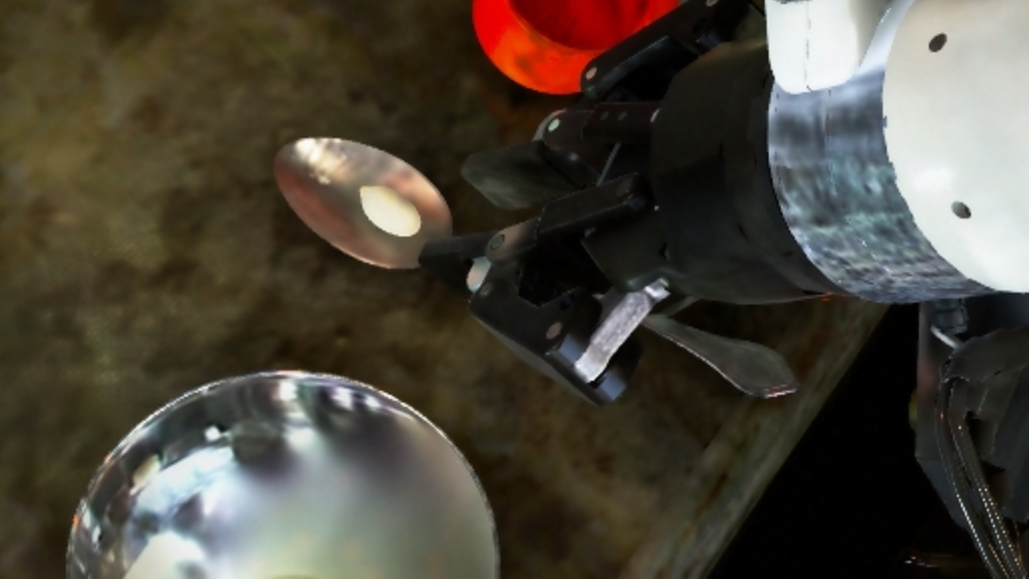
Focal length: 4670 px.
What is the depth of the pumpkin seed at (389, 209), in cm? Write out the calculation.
Physical size ~ 2.1 cm
Edge pixels: (366, 186), (414, 234)
Size in pixels = sqrt((414 - 366)**2 + (234 - 186)**2) = 68 px
Distance = focal length * physical size / size in pixels = 4670 * 2.1 / 68 = 144.2 cm
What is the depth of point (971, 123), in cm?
118.4
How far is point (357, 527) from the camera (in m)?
1.380
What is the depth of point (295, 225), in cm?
144.4
